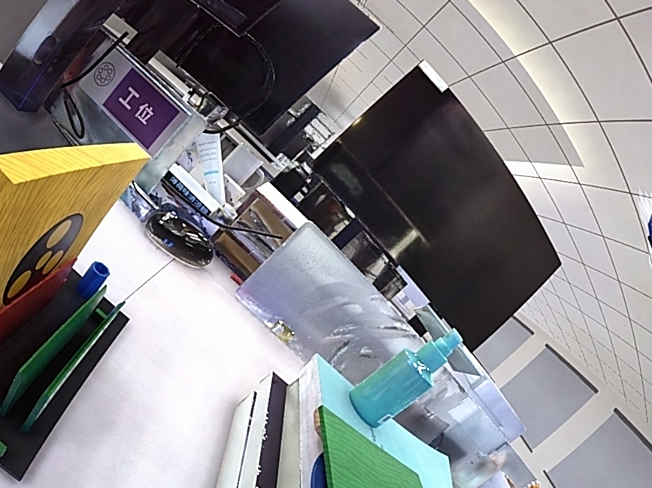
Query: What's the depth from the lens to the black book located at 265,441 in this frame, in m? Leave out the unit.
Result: 0.256
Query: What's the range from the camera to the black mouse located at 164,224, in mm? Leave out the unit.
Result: 456
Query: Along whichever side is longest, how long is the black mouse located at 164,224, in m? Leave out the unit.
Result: 0.112
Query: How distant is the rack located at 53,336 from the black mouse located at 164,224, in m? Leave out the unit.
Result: 0.308
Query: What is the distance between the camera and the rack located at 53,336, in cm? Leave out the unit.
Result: 16.7
